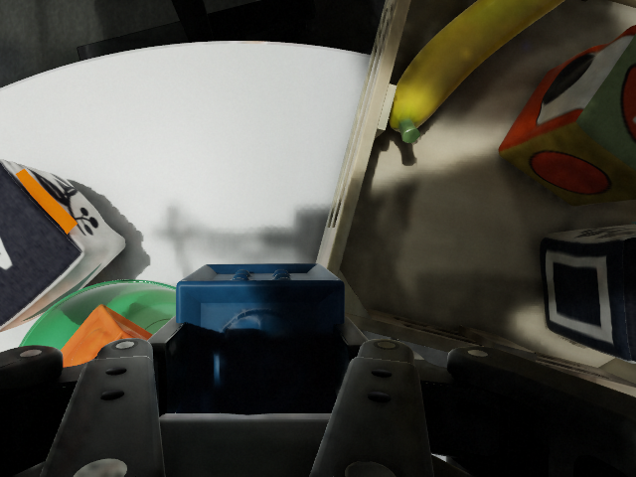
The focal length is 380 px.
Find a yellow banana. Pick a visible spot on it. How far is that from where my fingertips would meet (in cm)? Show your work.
Where the fingertips would meet: pixel (260, 341), depth ≈ 13.7 cm
Yellow banana: pixel (422, 75), depth ≈ 26.3 cm
Ahead = object depth - fingertip depth = 26.3 - 13.7 = 12.6 cm
Right of the fingertips ≈ 10.9 cm
Down from the fingertips ≈ -15.0 cm
Straight-line distance = sqrt(ahead^2 + right^2 + down^2) = sqrt(12.6^2 + 10.9^2 + (-15.0)^2) = 22.4 cm
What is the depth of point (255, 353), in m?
0.12
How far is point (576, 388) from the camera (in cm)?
6.5
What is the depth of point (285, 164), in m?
0.31
